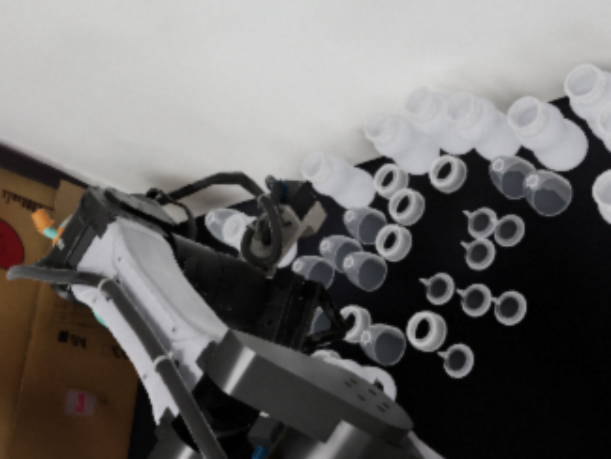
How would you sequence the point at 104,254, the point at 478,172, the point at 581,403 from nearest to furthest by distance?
the point at 104,254 → the point at 581,403 → the point at 478,172

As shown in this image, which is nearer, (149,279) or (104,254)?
(149,279)

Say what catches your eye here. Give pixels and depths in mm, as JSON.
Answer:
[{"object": "ring", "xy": [425, 343], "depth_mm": 890}, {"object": "cap", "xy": [388, 343], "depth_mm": 912}]

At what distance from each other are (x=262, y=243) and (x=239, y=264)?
0.097 ft

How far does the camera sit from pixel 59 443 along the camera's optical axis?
1.122m

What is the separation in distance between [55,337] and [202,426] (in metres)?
0.798

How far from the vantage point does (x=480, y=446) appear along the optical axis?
0.829 m

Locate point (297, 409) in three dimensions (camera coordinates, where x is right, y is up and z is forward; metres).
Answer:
(-0.004, -0.095, 0.435)

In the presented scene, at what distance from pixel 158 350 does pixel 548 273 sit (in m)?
0.504

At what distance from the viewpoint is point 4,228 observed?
114.2 cm

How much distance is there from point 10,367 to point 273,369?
78.4 cm

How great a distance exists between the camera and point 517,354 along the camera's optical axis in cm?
83.3

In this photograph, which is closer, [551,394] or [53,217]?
[551,394]

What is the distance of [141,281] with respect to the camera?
519mm

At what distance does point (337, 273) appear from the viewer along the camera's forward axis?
3.393ft

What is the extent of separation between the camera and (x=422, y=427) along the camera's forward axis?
2.891ft

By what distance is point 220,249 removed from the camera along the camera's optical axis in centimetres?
120.4

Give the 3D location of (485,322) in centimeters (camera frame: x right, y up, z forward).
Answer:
(19.2, -9.9, 87.0)
